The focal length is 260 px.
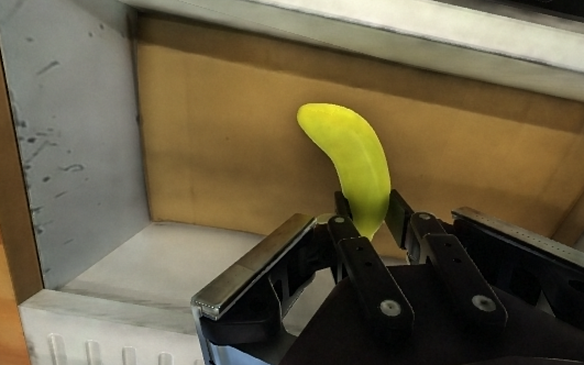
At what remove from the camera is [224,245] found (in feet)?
0.703

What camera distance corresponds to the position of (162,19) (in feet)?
0.556

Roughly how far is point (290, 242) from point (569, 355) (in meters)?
0.084

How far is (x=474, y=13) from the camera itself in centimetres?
8.4

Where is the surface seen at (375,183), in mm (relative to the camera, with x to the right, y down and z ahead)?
(48, 0, 140)

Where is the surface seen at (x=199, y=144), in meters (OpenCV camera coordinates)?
(-0.062, -0.027, 0.197)

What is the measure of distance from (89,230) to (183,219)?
66mm

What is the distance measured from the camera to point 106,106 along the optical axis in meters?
0.167

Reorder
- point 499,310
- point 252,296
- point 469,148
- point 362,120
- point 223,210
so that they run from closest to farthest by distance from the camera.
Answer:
point 499,310, point 252,296, point 362,120, point 469,148, point 223,210

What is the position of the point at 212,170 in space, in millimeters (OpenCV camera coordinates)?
(-56, -8, 205)

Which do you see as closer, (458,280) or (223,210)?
(458,280)

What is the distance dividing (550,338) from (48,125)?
0.205 meters

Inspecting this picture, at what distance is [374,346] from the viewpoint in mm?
63

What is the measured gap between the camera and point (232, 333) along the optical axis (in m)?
0.075

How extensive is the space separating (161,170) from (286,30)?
0.139m

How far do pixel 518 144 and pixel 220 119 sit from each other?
20.2 cm

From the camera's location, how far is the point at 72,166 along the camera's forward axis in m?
0.154

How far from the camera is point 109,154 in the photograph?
0.176 metres

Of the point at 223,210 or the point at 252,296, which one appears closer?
the point at 252,296

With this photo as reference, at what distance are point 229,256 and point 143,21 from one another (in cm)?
16.3

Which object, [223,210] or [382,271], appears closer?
[382,271]

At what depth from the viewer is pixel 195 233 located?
0.226 metres

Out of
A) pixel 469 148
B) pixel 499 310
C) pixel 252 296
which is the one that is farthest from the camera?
pixel 469 148
